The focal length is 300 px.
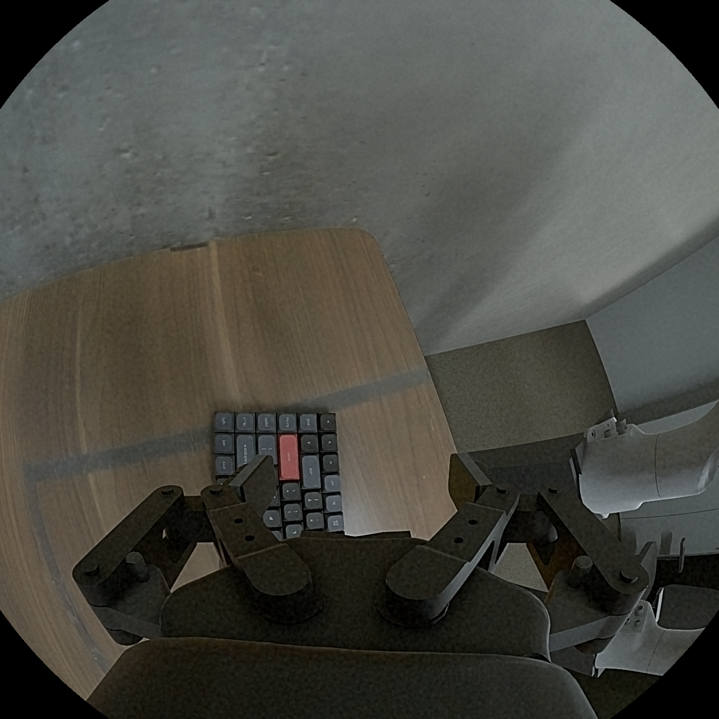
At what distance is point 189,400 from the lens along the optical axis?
10.03 inches

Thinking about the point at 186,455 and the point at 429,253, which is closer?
the point at 186,455

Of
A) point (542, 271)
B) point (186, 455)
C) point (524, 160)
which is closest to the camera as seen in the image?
point (186, 455)

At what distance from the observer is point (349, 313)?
344 millimetres

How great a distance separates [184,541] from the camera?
8.3 cm

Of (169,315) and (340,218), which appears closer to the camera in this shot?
(169,315)

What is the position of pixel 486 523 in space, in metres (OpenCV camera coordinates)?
(0.032, 0.042, 0.065)

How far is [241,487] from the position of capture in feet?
0.326

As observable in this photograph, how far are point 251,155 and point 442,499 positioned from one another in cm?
41.4

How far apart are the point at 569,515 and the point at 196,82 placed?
1.092ft

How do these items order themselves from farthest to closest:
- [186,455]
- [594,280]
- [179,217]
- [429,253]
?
[594,280] > [429,253] > [179,217] > [186,455]

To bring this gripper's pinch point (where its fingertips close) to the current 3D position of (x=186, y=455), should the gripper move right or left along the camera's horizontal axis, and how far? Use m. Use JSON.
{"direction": "left", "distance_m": 0.161}

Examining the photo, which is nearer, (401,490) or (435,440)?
(401,490)

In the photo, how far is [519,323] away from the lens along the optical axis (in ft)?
4.581

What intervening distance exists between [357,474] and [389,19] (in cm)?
41.5

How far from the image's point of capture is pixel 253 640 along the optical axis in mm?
35

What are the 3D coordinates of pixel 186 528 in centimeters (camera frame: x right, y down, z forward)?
(-6.1, 6.0, 8.3)

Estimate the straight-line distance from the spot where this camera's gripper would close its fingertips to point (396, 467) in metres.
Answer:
0.175

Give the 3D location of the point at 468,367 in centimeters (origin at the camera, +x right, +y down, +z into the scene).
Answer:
(56.9, 4.0, 150.4)

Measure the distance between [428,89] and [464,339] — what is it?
4.054 feet

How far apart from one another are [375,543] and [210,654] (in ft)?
0.197

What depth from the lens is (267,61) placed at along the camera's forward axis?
146mm

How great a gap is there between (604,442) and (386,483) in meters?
0.393

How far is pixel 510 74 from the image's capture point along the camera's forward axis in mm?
185

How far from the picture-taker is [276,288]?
12.75 inches

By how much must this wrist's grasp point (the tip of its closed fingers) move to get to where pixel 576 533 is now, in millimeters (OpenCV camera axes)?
(57, -8, -85)

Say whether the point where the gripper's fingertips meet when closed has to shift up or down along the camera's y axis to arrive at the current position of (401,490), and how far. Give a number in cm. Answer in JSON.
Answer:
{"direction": "down", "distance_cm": 8.3}
